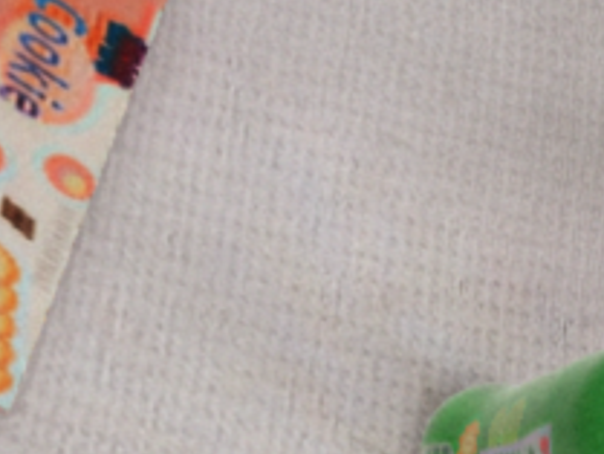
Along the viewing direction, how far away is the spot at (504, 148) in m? 0.719 metres
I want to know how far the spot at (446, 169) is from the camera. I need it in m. 0.709 metres
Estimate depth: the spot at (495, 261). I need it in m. 0.705 metres
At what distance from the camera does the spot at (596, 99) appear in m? 0.737 metres
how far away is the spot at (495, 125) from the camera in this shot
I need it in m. 0.720 metres
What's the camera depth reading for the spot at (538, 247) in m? 0.712 metres
